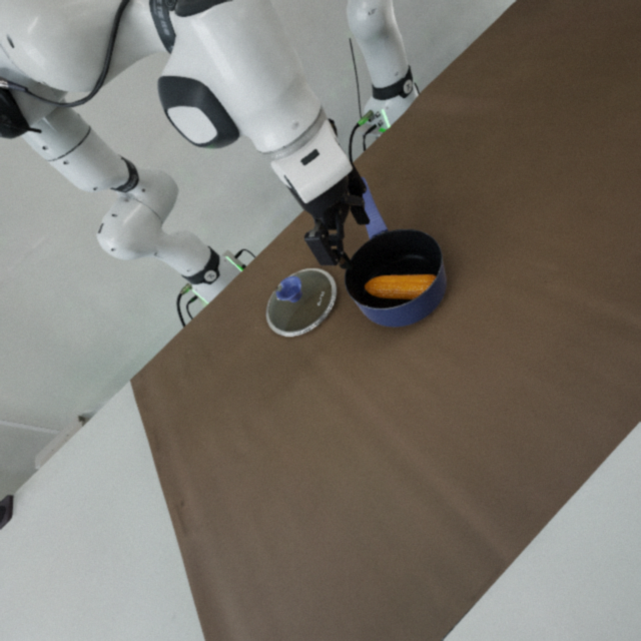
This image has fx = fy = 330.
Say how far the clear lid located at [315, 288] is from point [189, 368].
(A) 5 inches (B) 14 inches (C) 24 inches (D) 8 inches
(B) 14 inches
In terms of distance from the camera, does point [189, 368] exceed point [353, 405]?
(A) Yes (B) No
(A) Yes
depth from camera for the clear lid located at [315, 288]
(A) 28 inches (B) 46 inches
(A) 28 inches
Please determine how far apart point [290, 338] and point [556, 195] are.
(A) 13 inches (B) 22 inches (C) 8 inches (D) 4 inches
(B) 22 inches
